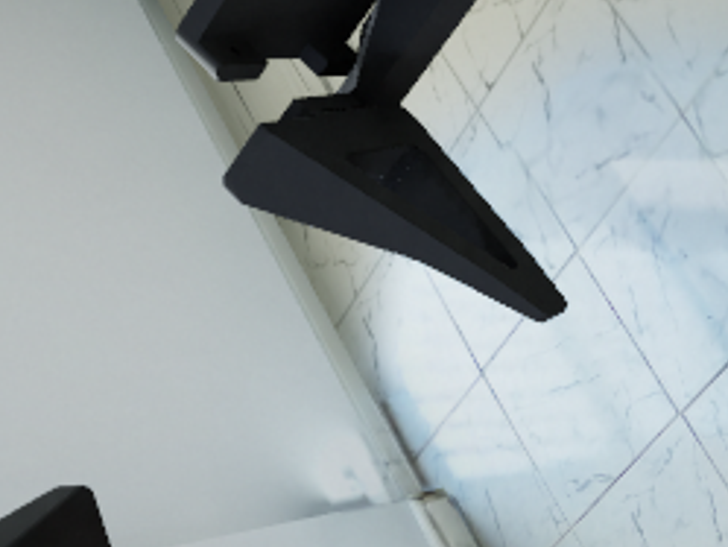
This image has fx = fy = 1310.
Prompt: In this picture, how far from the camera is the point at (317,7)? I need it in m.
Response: I'd say 0.335 m.

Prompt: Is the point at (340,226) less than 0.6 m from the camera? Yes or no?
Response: Yes

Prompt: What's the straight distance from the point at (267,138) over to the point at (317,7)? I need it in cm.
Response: 5.1 cm

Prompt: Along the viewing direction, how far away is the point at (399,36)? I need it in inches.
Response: Depth: 13.1 in.

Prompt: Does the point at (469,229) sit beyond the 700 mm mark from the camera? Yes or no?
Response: No

